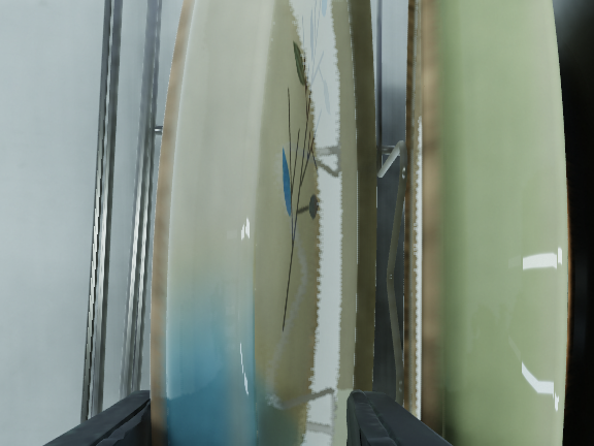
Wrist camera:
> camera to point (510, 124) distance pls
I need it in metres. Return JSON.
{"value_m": 0.086}
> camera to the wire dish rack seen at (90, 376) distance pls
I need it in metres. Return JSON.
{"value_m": 0.161}
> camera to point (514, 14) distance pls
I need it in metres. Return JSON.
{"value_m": 0.091}
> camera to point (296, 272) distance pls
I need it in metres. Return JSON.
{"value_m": 0.137}
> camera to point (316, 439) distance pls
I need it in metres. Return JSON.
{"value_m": 0.167}
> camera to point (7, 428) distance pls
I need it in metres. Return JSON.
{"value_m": 0.260}
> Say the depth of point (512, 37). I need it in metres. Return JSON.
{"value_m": 0.090}
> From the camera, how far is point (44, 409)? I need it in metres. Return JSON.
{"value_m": 0.263}
